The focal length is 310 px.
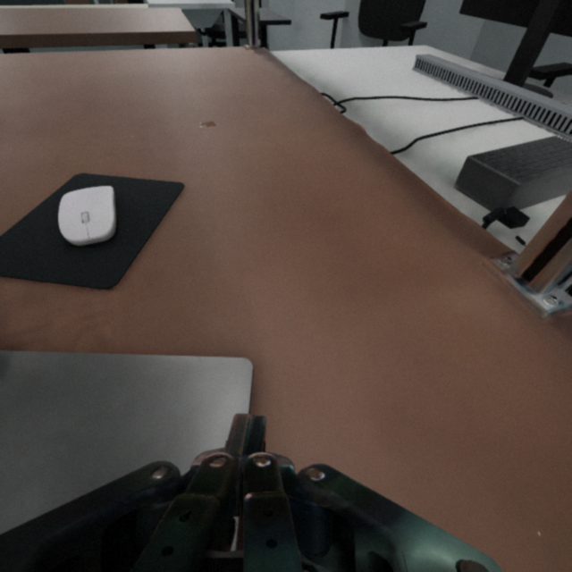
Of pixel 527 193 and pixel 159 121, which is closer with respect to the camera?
pixel 527 193

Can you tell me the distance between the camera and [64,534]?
7.6cm

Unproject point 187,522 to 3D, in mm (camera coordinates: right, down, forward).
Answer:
(-24, 56, 74)

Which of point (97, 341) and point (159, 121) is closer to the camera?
point (97, 341)

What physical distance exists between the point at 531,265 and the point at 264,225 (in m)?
0.287

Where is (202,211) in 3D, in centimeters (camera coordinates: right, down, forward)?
(-10.8, -9.7, 40.2)

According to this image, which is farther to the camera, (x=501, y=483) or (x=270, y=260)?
(x=270, y=260)

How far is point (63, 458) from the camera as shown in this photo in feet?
0.626

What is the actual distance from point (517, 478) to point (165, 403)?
9.49 inches

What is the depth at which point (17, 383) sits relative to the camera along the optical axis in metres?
0.222

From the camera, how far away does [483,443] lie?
0.718 ft

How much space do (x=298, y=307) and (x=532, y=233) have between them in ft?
1.141

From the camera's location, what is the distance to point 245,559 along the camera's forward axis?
0.213ft

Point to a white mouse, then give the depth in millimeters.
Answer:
[97,221], 344 millimeters

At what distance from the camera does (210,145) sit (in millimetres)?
537

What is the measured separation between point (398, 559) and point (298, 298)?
0.241m

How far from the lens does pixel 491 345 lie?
275 millimetres

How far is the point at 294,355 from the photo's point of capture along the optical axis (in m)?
0.262
